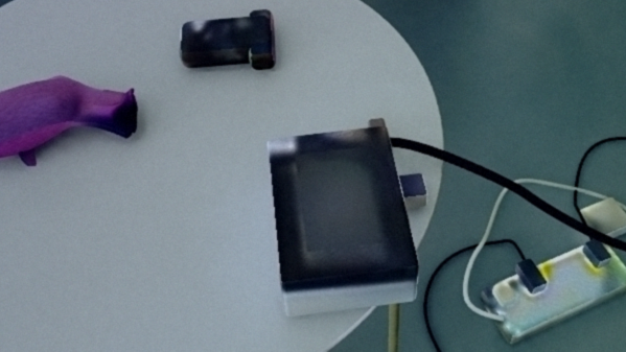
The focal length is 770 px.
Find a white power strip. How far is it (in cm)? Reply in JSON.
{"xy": [554, 298], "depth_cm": 125.5}
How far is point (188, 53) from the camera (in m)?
0.71
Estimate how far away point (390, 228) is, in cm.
53.5
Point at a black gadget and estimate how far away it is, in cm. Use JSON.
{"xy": [255, 44], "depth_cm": 70.7}
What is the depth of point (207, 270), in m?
0.58
